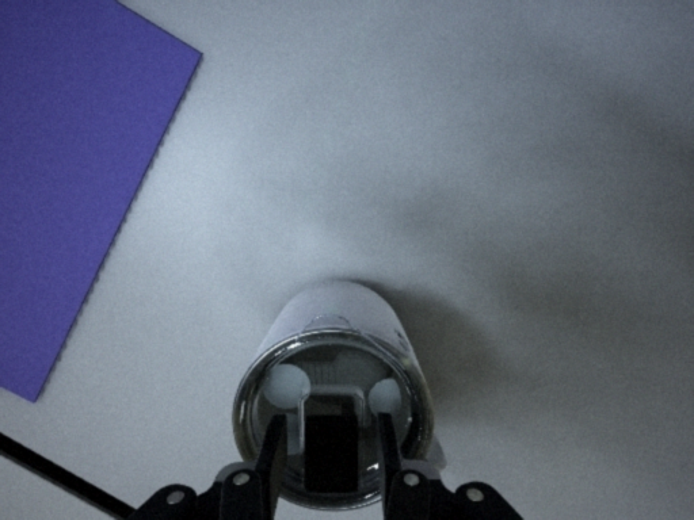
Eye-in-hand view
Input: What's the lateral misalignment of the spot at pixel (500, 396) relative to the jaws?
[A] left 4 in [B] right 4 in
Output: B
Input: Does the direction the gripper faces take it within 2 in of the spot at pixel (243, 248)?
[A] No [B] Yes
Output: A
Input: Along the direction of approach, how far does the spot at pixel (500, 396) lie ahead of the tips?
[A] 4 in [B] 7 in
Output: A
Input: Is the arm lined up on the white mug near (309, 301), give or take 0.81 in?
[A] No [B] Yes
Output: A
Input: Quick one: gripper-relative move to the spot at pixel (472, 165), all three components?
[A] right 3 in, down 5 in, forward 4 in [B] left 3 in, down 5 in, forward 4 in [C] right 3 in, up 5 in, forward 4 in [D] left 3 in, up 5 in, forward 4 in
Output: C
